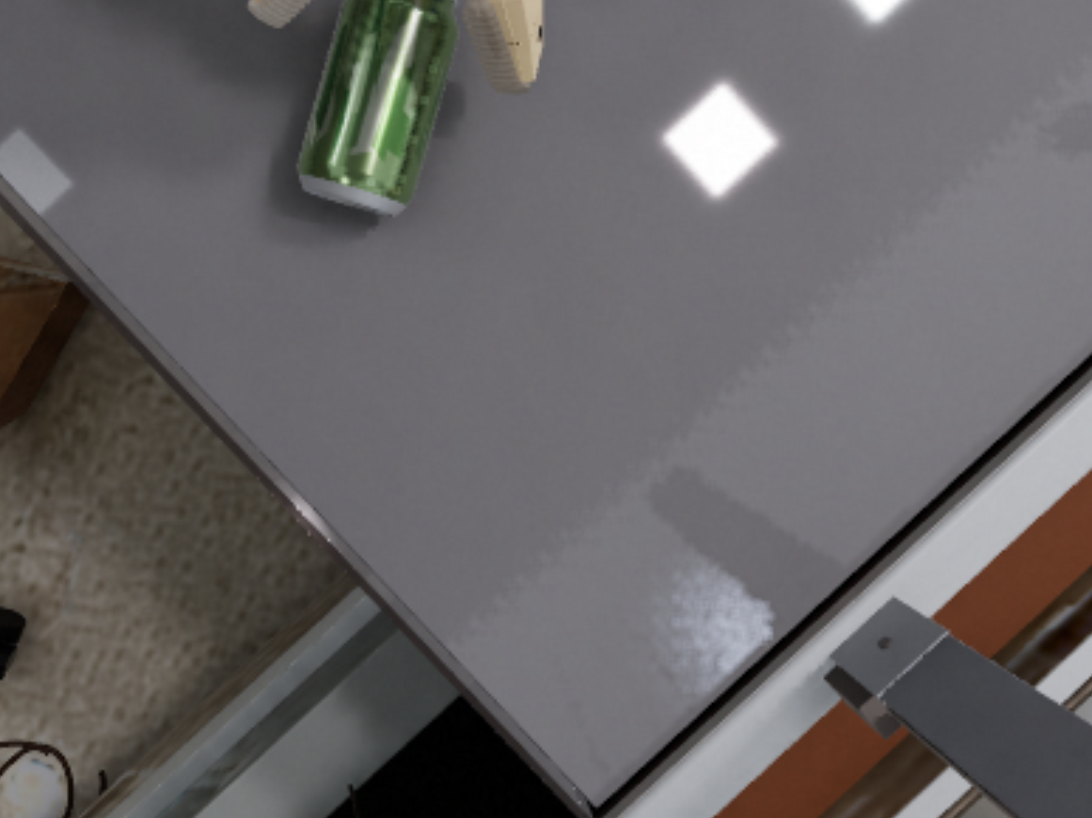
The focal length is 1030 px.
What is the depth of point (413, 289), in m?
0.600
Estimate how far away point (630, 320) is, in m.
0.608
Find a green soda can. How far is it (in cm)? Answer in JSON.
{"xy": [371, 167], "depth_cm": 53.1}
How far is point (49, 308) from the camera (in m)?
1.277
